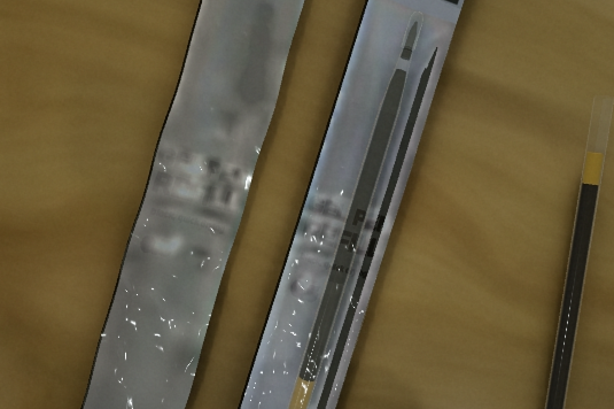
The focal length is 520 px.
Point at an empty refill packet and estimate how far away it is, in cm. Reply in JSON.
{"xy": [239, 43], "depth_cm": 13.6}
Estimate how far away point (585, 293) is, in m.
0.163
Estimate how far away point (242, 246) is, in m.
0.144
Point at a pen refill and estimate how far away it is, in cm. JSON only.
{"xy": [572, 284], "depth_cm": 15.7}
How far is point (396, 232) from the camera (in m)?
0.151
